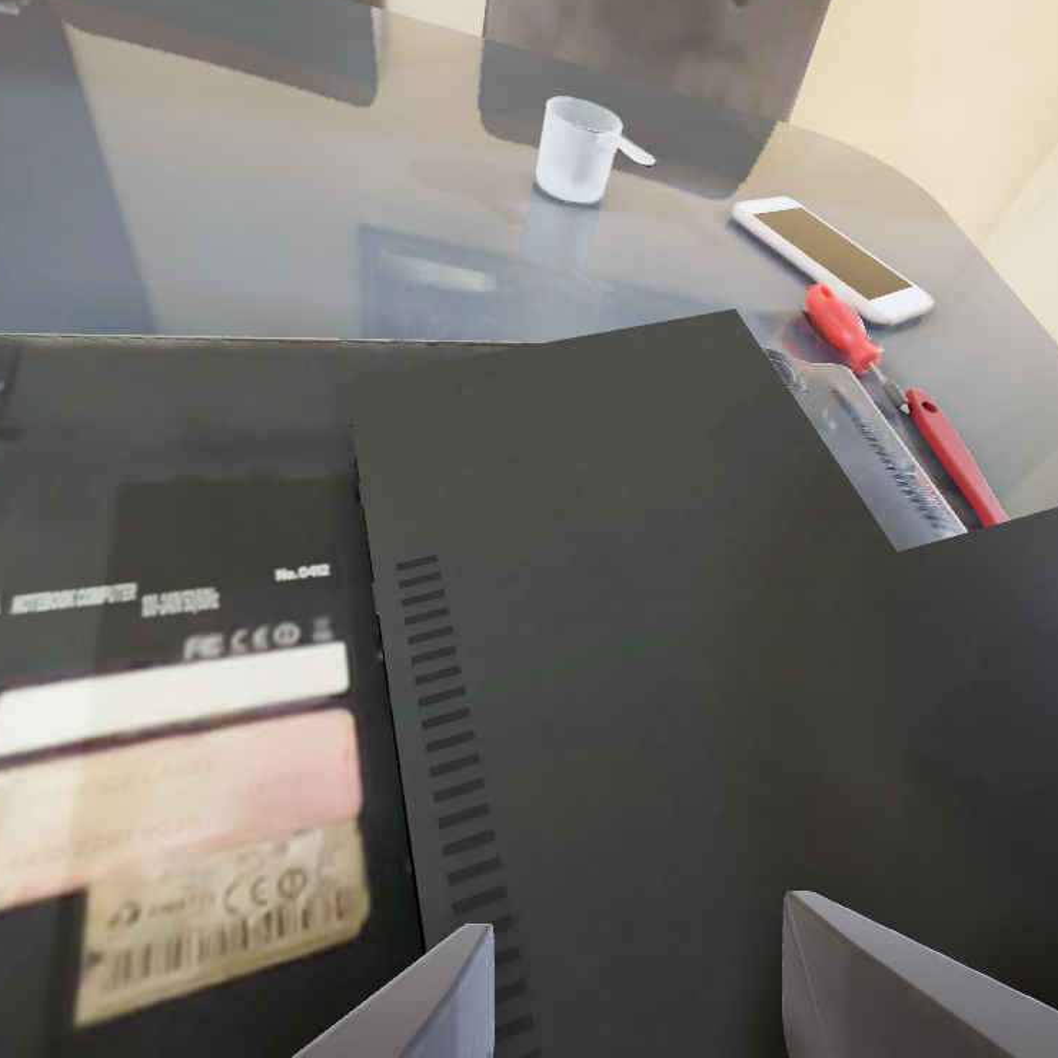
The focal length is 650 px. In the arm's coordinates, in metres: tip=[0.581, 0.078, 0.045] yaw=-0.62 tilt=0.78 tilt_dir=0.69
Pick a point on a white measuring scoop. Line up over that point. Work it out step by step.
White measuring scoop: at (562, 159)
Spot straight below the gripper: (554, 1000)
Offset right in the picture ≈ -0.007 m
Offset up in the picture ≈ 0.415 m
Picture right, in the arm's axes = (cos(yaw), sin(yaw)) = (cos(-0.62), sin(-0.62)) = (0.814, -0.581)
Picture up, in the arm's axes = (-sin(yaw), cos(yaw)) = (0.581, 0.814)
Move = offset right × picture right + offset up × picture up = -0.007 × (0.814, -0.581) + 0.415 × (0.581, 0.814) = (0.235, 0.342) m
Target = tip + move = (0.581, 0.078) + (0.235, 0.342) = (0.816, 0.420) m
Distance to move = √(0.235² + 0.342²) = 0.415 m
Lined up already (within 0.02 m)? 0.415 ≥ 0.02, so no
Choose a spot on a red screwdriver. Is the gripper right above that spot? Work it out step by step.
Red screwdriver: at (818, 306)
Spot straight below the gripper: (554, 1000)
Offset right in the picture ≈ 0.154 m
Offset up in the picture ≈ 0.332 m
Picture right, in the arm's axes = (cos(yaw), sin(yaw)) = (cos(-0.62), sin(-0.62)) = (0.814, -0.581)
Picture up, in the arm's axes = (-sin(yaw), cos(yaw)) = (0.581, 0.814)
Move = offset right × picture right + offset up × picture up = 0.154 × (0.814, -0.581) + 0.332 × (0.581, 0.814) = (0.318, 0.181) m
Target = tip + move = (0.581, 0.078) + (0.318, 0.181) = (0.899, 0.259) m
Distance to move = √(0.318² + 0.181²) = 0.366 m
Lined up (within 0.02 m)? 0.366 ≥ 0.02, so no
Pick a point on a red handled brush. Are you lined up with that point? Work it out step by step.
Red handled brush: at (930, 422)
Spot straight below the gripper: (554, 1000)
Offset right in the picture ≈ 0.206 m
Offset up in the picture ≈ 0.255 m
Picture right, in the arm's axes = (cos(yaw), sin(yaw)) = (cos(-0.62), sin(-0.62)) = (0.814, -0.581)
Picture up, in the arm's axes = (-sin(yaw), cos(yaw)) = (0.581, 0.814)
Move = offset right × picture right + offset up × picture up = 0.206 × (0.814, -0.581) + 0.255 × (0.581, 0.814) = (0.316, 0.088) m
Target = tip + move = (0.581, 0.078) + (0.316, 0.088) = (0.897, 0.166) m
Distance to move = √(0.316² + 0.088²) = 0.328 m
Lined up (within 0.02 m)? 0.328 ≥ 0.02, so no
